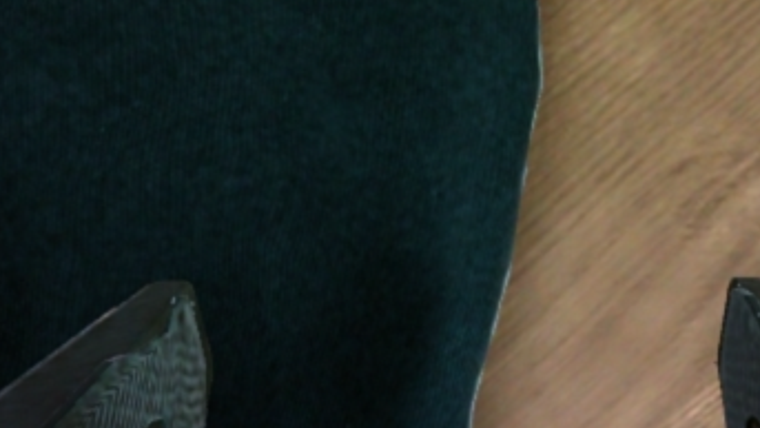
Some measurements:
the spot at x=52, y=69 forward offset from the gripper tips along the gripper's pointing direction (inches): 2.8
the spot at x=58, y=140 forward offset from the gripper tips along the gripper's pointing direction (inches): 2.5
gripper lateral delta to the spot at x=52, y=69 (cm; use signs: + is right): -7.6
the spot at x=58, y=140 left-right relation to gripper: left
